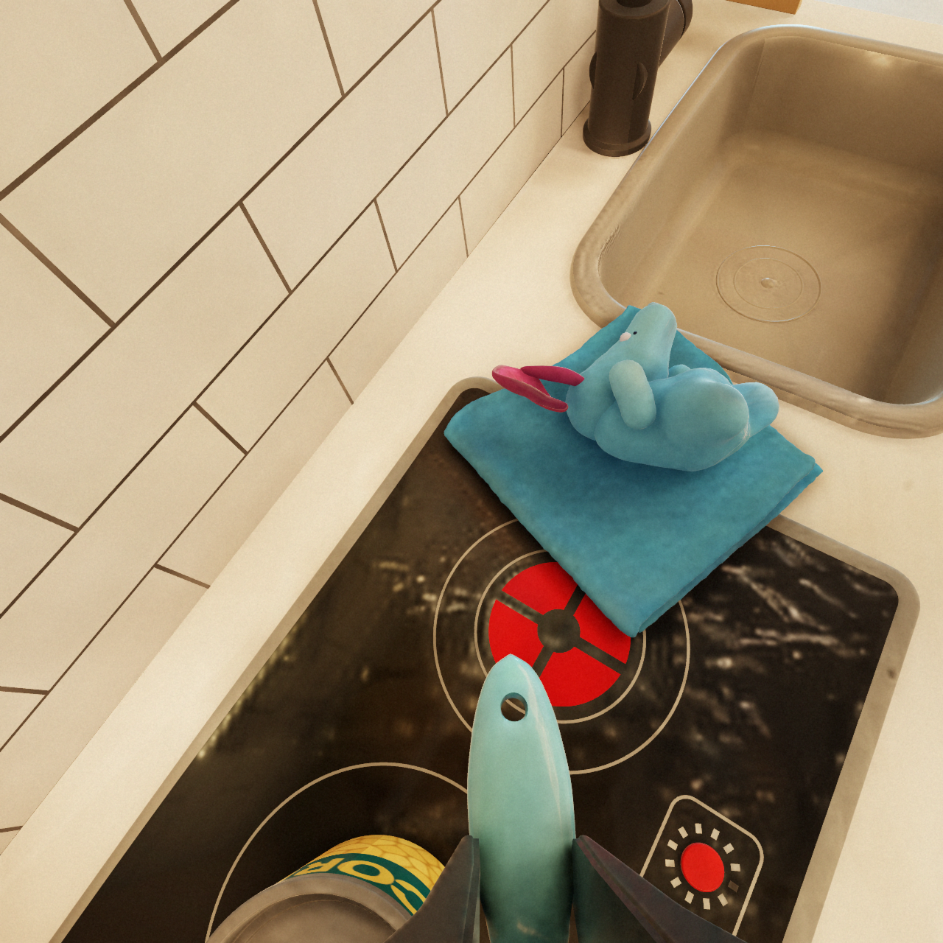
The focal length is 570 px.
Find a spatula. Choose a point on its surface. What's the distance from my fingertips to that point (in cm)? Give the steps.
Where the fingertips would meet: pixel (520, 855), depth ≈ 10.4 cm
Spatula: pixel (527, 768), depth ≈ 10.7 cm
Forward = object depth - fingertip depth = 10.7 - 10.4 = 0.3 cm
Right of the fingertips ≈ 0.2 cm
Down from the fingertips ≈ -1.4 cm
Distance = √(forward² + right² + down²) = √(0.3² + 0.2² + (-1.4)²) = 1.4 cm
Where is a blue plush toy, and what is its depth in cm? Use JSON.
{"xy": [675, 422], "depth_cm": 18.6}
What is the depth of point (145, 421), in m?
0.169
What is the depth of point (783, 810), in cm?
17.8
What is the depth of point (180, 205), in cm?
14.7
